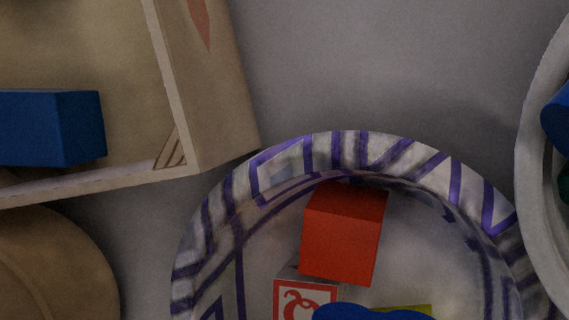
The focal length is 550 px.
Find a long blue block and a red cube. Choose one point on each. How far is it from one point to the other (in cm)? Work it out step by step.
Long blue block: pixel (76, 125), depth ≈ 21.9 cm
Red cube: pixel (354, 249), depth ≈ 20.4 cm
Offset across the image ≈ 12.2 cm
Depth offset = 21.9 - 20.4 = 1.5 cm
Total distance = √(offset across the image² + depth offset²) = √(12.2² + 1.5²) = 12.3 cm
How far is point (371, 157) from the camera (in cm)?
18.9
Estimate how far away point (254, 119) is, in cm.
23.0
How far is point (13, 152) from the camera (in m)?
0.21
